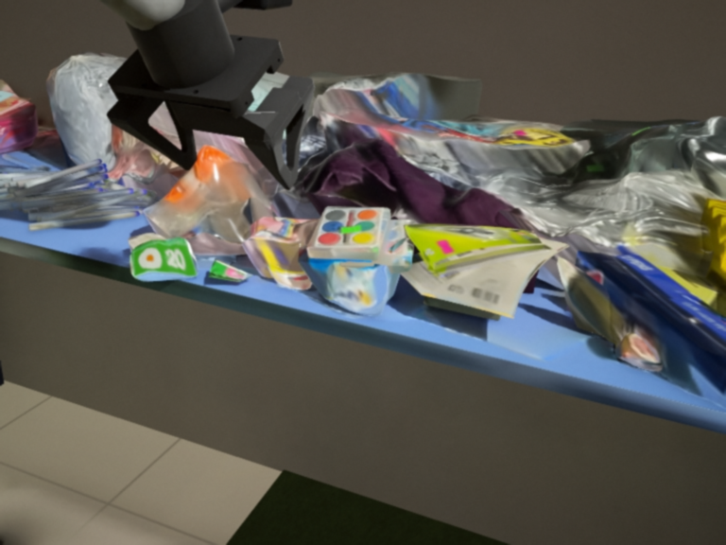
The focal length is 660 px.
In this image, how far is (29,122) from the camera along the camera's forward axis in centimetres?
124.6

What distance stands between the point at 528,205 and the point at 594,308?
17.2cm

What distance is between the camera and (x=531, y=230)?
0.735 m

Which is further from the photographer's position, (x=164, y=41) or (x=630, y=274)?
(x=630, y=274)

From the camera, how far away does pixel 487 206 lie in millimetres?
756

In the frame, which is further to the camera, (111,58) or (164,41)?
(111,58)

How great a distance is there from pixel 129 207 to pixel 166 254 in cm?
24.5

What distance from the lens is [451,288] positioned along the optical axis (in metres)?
0.661

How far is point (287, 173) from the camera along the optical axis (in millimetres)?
476

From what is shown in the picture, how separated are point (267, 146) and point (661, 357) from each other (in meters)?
0.424

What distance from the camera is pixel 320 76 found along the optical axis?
1120 mm

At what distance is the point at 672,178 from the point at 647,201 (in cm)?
5.5

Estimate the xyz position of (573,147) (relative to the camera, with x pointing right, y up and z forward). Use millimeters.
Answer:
(275, 164, 863)

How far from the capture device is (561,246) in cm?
69.3

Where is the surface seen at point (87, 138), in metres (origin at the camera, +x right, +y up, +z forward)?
(-0.450, 0.218, 1.077)

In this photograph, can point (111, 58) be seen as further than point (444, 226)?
Yes

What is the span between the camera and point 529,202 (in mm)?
801
